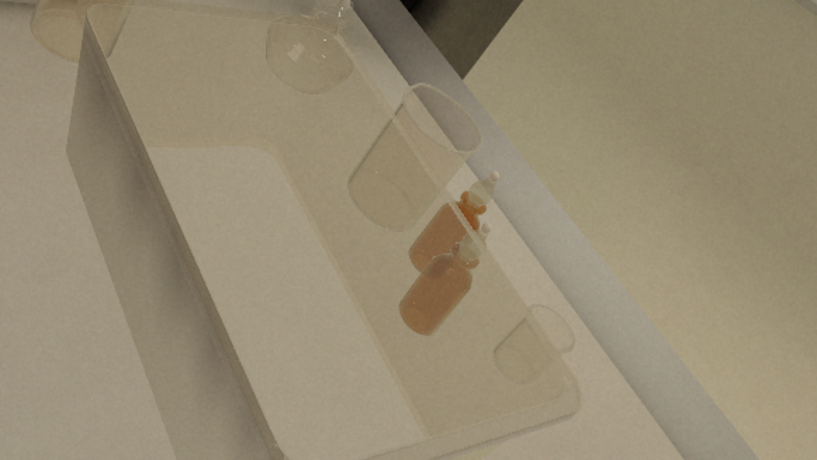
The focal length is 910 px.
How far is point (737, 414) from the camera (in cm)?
220.7
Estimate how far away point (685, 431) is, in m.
0.77
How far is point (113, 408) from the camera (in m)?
0.52
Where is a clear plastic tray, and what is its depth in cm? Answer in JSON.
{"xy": [274, 124], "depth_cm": 76.1}
